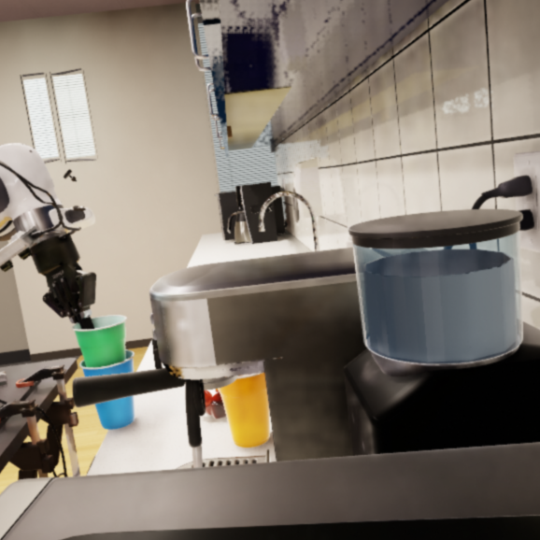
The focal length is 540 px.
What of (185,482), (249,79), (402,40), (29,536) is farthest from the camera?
(249,79)

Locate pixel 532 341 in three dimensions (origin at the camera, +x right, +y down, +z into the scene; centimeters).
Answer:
(18.4, 5.0, 38.1)

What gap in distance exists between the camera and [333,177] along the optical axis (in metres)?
1.911

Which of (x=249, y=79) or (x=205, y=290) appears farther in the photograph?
(x=249, y=79)

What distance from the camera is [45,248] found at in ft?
3.028

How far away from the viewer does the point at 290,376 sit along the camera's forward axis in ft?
1.665

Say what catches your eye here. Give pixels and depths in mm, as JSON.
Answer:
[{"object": "wall socket", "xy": [539, 202], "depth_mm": 639}, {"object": "filter holder", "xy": [149, 378], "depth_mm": 586}, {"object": "green plastic cup", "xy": [110, 349], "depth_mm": 912}, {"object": "black power plug", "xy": [519, 186], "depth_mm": 644}]

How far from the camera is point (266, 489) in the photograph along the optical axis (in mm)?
219

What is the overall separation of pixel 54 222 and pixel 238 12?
46.3 centimetres

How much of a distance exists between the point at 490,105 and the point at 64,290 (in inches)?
28.94

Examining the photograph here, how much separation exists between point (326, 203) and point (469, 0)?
1.365 m

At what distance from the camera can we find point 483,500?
19.6 cm

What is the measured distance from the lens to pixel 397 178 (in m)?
1.187

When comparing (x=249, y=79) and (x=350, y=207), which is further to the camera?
(x=350, y=207)

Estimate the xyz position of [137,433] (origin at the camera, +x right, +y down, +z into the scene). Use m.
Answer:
(-0.221, 0.274, 0.908)

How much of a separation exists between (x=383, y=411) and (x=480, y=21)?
1.995 feet

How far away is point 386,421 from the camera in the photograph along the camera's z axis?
1.140ft

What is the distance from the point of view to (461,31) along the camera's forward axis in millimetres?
790
